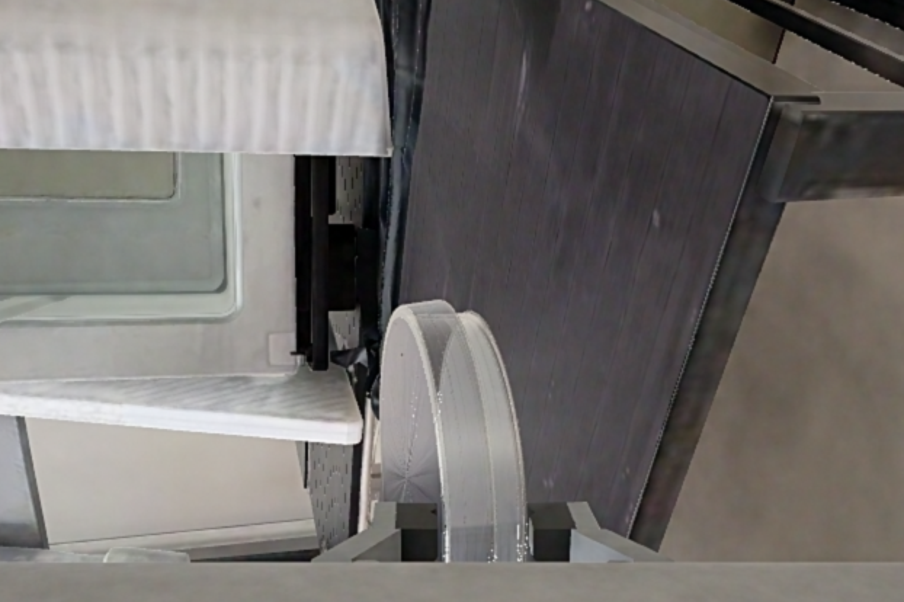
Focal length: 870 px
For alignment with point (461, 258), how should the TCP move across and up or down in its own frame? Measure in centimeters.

right: 0.3, then up: 4.2

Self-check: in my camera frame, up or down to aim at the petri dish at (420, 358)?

up

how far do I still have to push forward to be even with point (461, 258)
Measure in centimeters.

16.4

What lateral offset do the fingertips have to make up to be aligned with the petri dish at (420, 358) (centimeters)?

left: 1.4

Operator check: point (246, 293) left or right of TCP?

left

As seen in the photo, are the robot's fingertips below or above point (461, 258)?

below

